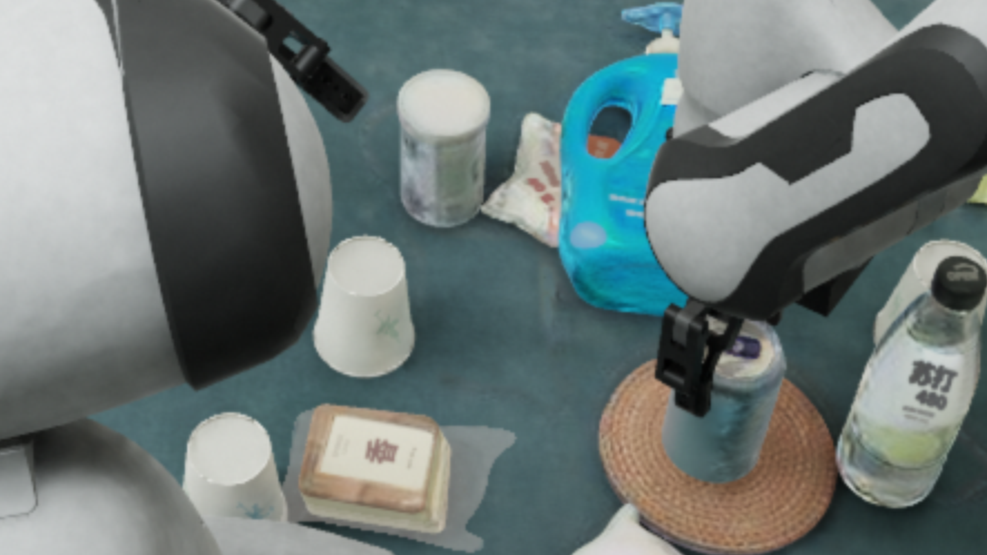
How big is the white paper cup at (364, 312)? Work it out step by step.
Physical span ≈ 9.9 cm
Opposite edges: (364, 236), (364, 376)
Span in the image = 376 - 236 = 140 px
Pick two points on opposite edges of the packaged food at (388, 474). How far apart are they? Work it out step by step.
Physical span ≈ 13.1 cm
Opposite edges: (289, 458), (485, 490)
Span in the image = sqrt((485 - 289)^2 + (490 - 458)^2) = 199 px
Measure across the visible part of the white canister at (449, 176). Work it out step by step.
Physical span ≈ 6.2 cm
Opposite edges: (401, 176), (483, 176)
Span in the image = 483 - 401 = 82 px
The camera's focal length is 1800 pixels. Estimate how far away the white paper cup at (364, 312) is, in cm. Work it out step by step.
Depth = focal length * physical span / span in the image = 1800 * 9.9 / 140 = 127.3 cm
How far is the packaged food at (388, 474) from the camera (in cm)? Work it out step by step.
Depth = focal length * physical span / span in the image = 1800 * 13.1 / 199 = 118.5 cm
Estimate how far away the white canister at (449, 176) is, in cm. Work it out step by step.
Depth = focal length * physical span / span in the image = 1800 * 6.2 / 82 = 136.1 cm
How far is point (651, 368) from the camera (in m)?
1.263
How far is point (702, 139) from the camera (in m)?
0.877
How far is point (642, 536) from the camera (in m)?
1.151
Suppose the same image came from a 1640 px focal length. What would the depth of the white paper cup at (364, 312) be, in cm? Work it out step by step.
Depth = focal length * physical span / span in the image = 1640 * 9.9 / 140 = 116.0 cm
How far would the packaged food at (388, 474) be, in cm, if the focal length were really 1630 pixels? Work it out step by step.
Depth = focal length * physical span / span in the image = 1630 * 13.1 / 199 = 107.3 cm
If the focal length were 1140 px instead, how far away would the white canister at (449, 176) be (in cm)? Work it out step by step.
Depth = focal length * physical span / span in the image = 1140 * 6.2 / 82 = 86.2 cm
